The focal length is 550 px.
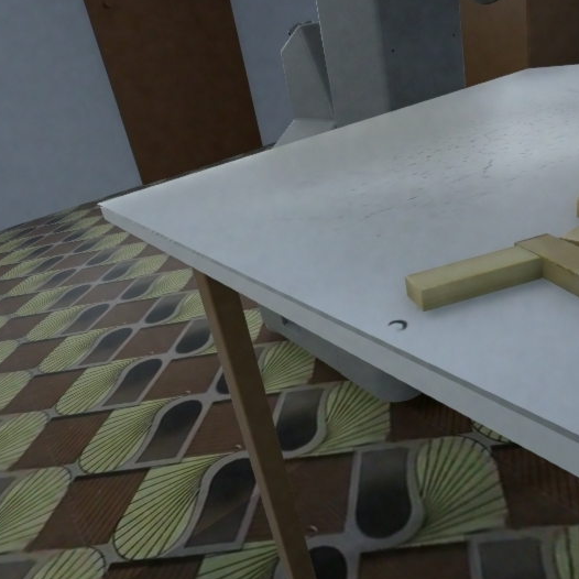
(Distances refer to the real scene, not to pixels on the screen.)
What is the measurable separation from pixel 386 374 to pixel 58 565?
57.5cm

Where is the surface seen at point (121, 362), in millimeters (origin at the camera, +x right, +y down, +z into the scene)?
(-410, 179, 1355)

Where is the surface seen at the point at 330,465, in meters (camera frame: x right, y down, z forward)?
(0.067, 0.285, 0.896)

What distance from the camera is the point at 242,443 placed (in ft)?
3.25

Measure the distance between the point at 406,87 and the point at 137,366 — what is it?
0.88 meters

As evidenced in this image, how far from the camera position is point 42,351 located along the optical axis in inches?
59.21

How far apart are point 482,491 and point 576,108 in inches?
21.30

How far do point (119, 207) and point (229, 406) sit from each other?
2.233 feet

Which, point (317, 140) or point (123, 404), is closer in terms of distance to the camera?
point (317, 140)

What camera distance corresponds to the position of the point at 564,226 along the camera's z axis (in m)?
0.26

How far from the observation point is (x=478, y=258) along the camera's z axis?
229mm

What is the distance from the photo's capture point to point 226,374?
57.6 cm

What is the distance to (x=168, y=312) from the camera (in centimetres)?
156.7

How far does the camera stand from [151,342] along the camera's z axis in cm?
141.7

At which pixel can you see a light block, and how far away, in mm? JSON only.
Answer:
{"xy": [449, 276], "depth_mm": 219}

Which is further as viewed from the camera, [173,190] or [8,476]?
[8,476]

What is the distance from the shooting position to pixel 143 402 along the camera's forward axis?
1176 millimetres

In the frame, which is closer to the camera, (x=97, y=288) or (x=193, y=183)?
(x=193, y=183)
